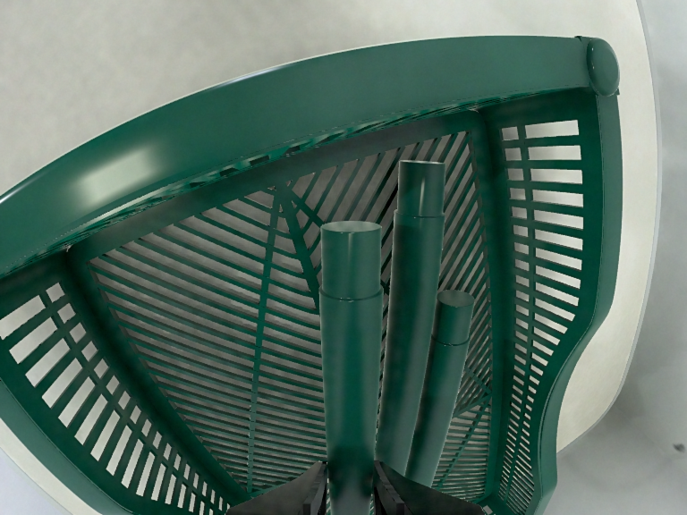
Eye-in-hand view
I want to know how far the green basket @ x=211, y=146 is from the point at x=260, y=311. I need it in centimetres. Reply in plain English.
~9.2 cm

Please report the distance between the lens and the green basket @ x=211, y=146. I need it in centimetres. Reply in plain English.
6.1 cm, roughly.

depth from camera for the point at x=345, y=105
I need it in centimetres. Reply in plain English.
Roughly 6.6 cm from the viewpoint.

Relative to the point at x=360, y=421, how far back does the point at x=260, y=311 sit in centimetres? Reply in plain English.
About 2.9 cm.

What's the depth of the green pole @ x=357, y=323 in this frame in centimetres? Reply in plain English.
Estimated at 10.0 cm.

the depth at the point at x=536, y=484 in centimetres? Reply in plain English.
Around 19.5 cm.

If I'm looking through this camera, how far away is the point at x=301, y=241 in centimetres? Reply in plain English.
Maybe 13.6 cm.

